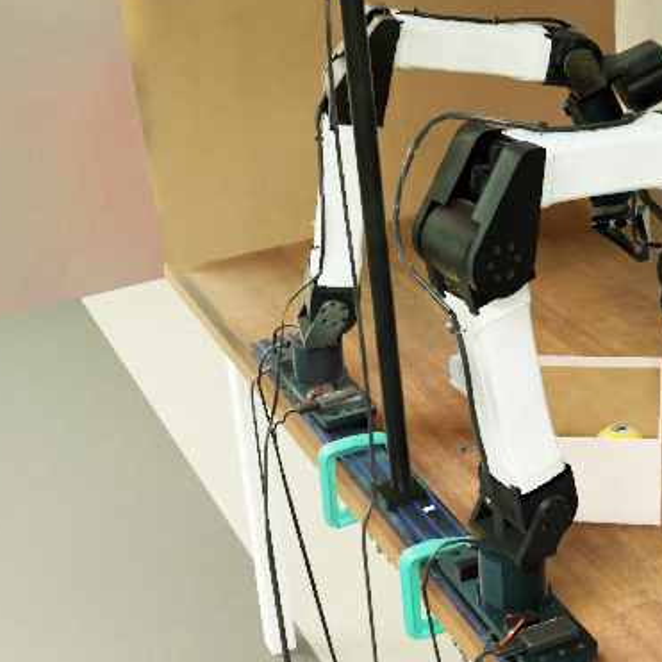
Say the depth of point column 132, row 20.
6.8 feet

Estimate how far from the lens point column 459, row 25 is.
5.2 feet

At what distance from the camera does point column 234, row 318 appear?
6.7 feet

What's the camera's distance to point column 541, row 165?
3.6 feet

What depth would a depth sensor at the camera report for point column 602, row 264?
6.9 feet

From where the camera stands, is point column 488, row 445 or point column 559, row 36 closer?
point column 488, row 445

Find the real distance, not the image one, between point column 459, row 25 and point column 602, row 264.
2.1 feet

